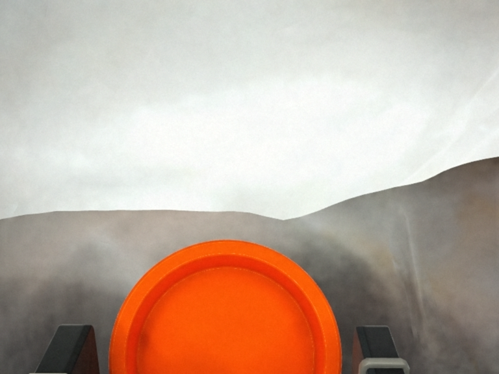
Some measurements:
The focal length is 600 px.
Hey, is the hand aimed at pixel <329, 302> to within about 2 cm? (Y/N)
N
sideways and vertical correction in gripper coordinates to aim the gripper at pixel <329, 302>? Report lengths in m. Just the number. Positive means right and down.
(0.031, 0.022)
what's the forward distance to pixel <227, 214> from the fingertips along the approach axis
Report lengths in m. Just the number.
0.074
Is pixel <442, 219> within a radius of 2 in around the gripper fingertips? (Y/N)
N
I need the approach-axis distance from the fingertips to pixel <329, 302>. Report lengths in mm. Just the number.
56
